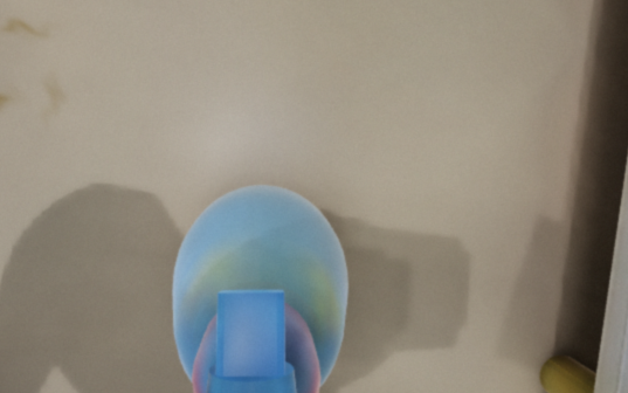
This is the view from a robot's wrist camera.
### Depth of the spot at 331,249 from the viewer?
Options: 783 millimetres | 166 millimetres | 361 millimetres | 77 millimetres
166 millimetres

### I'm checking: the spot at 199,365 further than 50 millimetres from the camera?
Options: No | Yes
Yes

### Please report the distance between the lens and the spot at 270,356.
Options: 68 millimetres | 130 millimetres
68 millimetres

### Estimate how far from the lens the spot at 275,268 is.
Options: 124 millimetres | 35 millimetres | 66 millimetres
124 millimetres

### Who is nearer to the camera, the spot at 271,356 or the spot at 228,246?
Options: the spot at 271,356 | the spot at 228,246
the spot at 271,356

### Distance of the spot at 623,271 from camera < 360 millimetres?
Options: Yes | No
Yes

